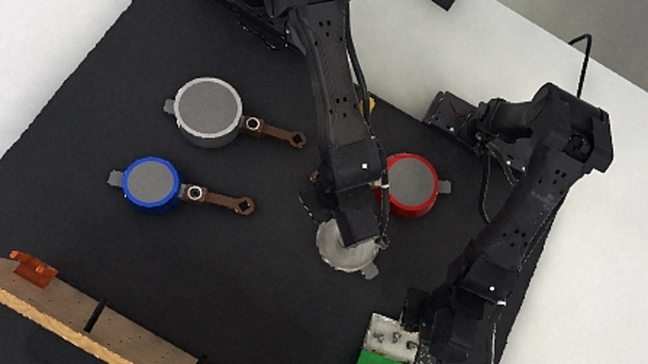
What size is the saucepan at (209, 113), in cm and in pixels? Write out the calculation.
Actual size ≈ 12.7 cm
Edge pixels: (186, 84), (231, 140)
Apparent size = √((231 - 186)² + (140 - 84)²) = 72 px
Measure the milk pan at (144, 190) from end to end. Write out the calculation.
Actual size ≈ 10.7 cm
Edge pixels: (130, 163), (175, 208)
Apparent size = √((175 - 130)² + (208 - 163)²) = 64 px
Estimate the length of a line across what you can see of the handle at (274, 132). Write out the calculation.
Actual size ≈ 12.3 cm
Edge pixels: (243, 123), (305, 141)
Apparent size = √((305 - 243)² + (141 - 123)²) = 65 px
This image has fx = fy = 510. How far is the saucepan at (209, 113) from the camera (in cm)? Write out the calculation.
Distance from the camera = focal length · actual size / apparent size = 510 · 12.7 / 72 = 90.0 cm
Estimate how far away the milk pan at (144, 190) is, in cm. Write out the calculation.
Distance from the camera = focal length · actual size / apparent size = 510 · 10.7 / 64 = 85.3 cm
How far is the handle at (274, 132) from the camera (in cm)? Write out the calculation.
Distance from the camera = focal length · actual size / apparent size = 510 · 12.3 / 65 = 96.5 cm
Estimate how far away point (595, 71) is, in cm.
128.0
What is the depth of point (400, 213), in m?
1.022
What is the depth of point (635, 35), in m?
2.288
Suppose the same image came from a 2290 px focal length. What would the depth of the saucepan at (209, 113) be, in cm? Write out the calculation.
Distance from the camera = focal length · actual size / apparent size = 2290 · 12.7 / 72 = 403.9 cm
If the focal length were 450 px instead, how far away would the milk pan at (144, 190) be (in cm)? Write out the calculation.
Distance from the camera = focal length · actual size / apparent size = 450 · 10.7 / 64 = 75.2 cm
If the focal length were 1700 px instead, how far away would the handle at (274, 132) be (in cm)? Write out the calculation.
Distance from the camera = focal length · actual size / apparent size = 1700 · 12.3 / 65 = 321.7 cm
